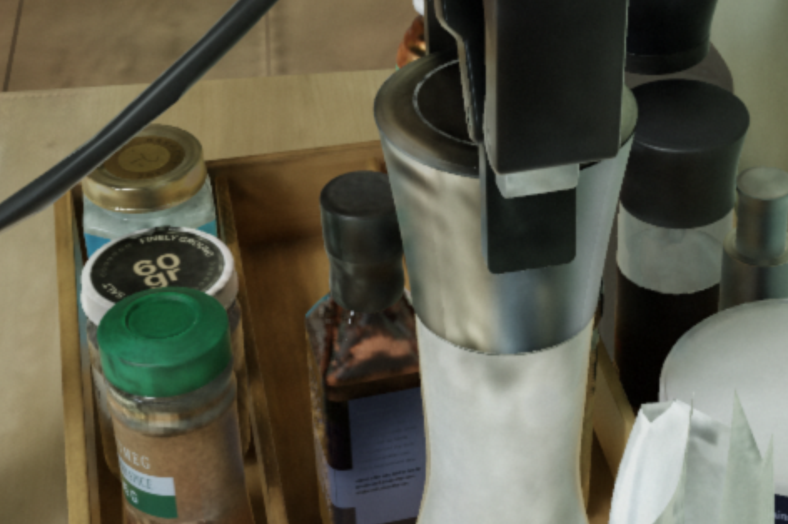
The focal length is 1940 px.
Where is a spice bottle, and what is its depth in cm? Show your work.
Location: (159, 458)
Endpoints: (122, 496), (245, 478)
Apparent size = √((245 − 122)² + (496 − 478)²) = 124 px
Actual size ≈ 4.0 cm
Depth = focal length × actual size / apparent size = 1940 × 4.0 / 124 = 62.6 cm
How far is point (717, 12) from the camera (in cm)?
93.5
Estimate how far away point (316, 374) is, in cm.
64.1
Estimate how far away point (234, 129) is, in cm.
93.5
